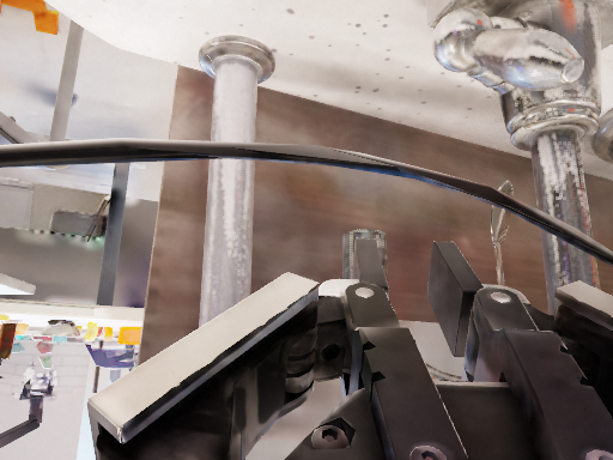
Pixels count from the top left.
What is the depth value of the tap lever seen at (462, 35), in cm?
19.5 cm or so.
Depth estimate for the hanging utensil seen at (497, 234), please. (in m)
Its depth is about 0.304 m.
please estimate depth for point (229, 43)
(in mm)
Roughly 270 mm from the viewpoint.
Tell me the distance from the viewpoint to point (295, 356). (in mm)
I'd estimate 120 mm.
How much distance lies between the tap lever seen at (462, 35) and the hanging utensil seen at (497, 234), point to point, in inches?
~5.7 in
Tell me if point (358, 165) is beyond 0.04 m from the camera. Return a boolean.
true
